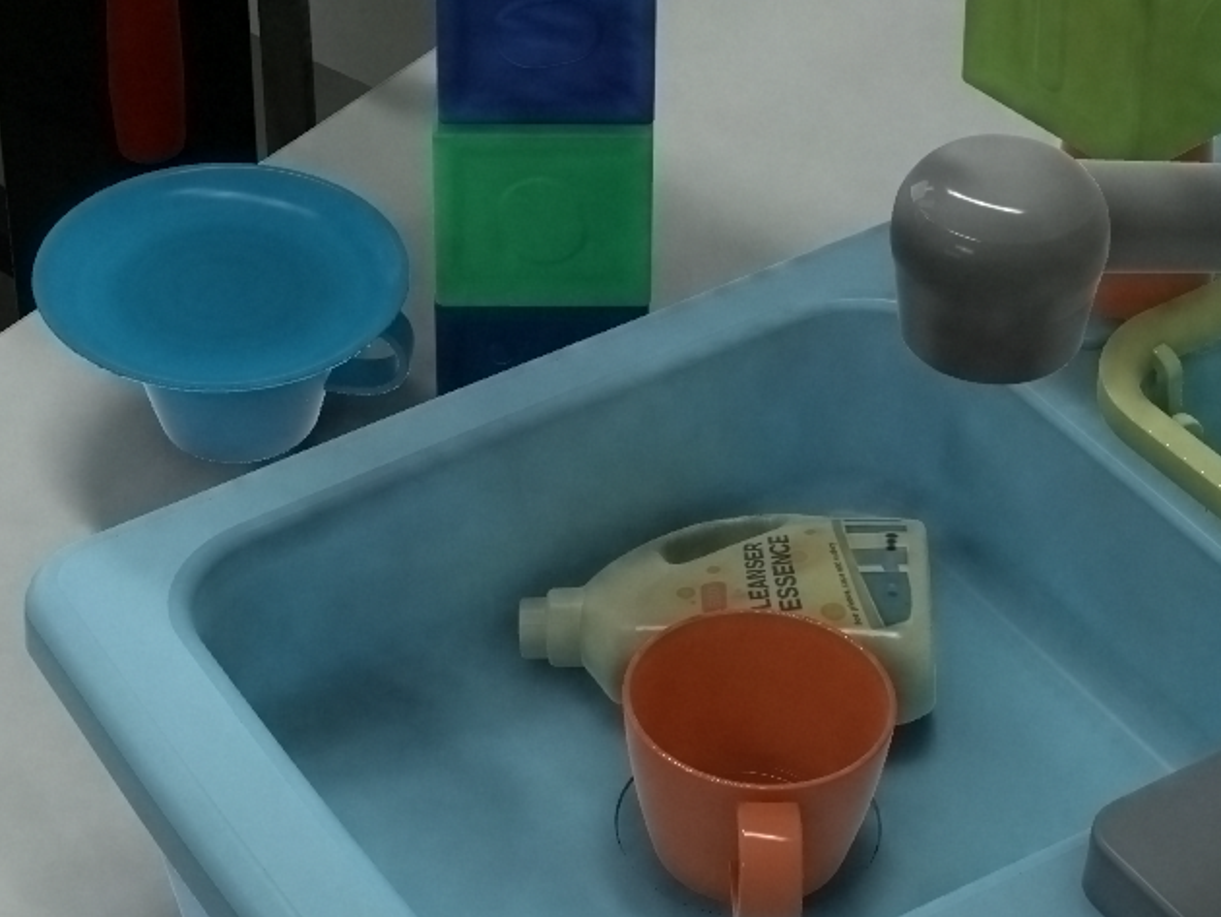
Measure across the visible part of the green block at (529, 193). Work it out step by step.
Physical span ≈ 5.5 cm
Edge pixels: (432, 193), (652, 193)
Span in the image = 652 − 432 = 220 px
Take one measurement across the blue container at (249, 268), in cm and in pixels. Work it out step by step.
Physical span ≈ 9.8 cm
Edge pixels: (33, 277), (410, 277)
Span in the image = 410 − 33 = 377 px
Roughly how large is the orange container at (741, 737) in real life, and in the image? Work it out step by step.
Physical span ≈ 6.4 cm
Edge pixels: (677, 880), (808, 616)
Span in the image = √((808 − 677)² + (880 − 616)²) = 295 px
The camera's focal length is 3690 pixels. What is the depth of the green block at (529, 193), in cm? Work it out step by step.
Depth = focal length × physical span / span in the image = 3690 × 5.5 / 220 = 92.2 cm
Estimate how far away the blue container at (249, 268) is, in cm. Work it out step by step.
Depth = focal length × physical span / span in the image = 3690 × 9.8 / 377 = 95.9 cm
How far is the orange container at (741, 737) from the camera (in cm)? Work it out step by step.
Depth = focal length × physical span / span in the image = 3690 × 6.4 / 295 = 80.1 cm
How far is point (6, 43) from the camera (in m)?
1.354
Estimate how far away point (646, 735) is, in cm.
77.1
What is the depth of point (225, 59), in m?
1.362
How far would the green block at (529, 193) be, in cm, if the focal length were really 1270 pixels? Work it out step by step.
Depth = focal length × physical span / span in the image = 1270 × 5.5 / 220 = 31.8 cm
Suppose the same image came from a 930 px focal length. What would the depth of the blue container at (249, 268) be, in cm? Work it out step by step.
Depth = focal length × physical span / span in the image = 930 × 9.8 / 377 = 24.2 cm
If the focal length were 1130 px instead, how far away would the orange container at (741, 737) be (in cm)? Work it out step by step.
Depth = focal length × physical span / span in the image = 1130 × 6.4 / 295 = 24.5 cm
